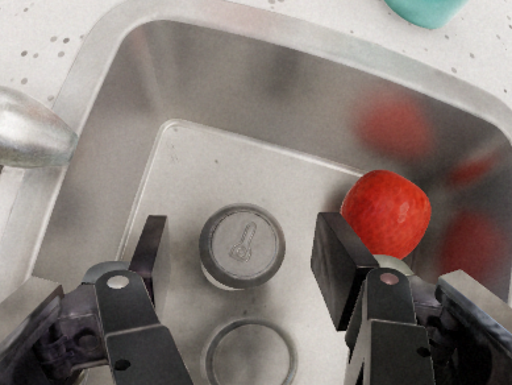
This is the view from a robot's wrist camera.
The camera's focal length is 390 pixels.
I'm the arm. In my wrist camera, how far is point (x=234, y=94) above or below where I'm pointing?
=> up: 1.8 inches
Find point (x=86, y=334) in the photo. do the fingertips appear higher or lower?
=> higher
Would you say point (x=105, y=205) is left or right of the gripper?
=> left
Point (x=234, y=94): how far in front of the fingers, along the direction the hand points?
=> about 1.8 inches
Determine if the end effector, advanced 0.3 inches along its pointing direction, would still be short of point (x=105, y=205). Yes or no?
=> yes
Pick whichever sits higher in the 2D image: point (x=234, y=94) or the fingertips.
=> point (x=234, y=94)
